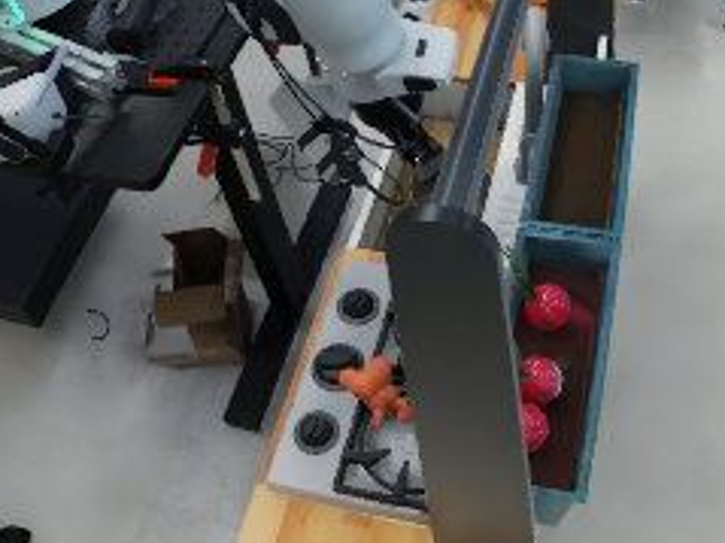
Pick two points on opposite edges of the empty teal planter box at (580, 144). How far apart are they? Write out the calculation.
Physical span ≈ 10.0 cm
Edges: (537, 139), (630, 151)
Span in pixels = √((630 − 537)² + (151 − 139)²) = 94 px
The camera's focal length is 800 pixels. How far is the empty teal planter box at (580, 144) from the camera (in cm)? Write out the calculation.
Distance from the camera = focal length × physical span ÷ span in pixels = 800 × 10.0 ÷ 94 = 85.1 cm
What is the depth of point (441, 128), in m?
1.22
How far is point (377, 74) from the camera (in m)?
0.72
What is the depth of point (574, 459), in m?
0.64
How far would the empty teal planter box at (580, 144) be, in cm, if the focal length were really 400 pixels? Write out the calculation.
Distance from the camera = focal length × physical span ÷ span in pixels = 400 × 10.0 ÷ 94 = 42.6 cm
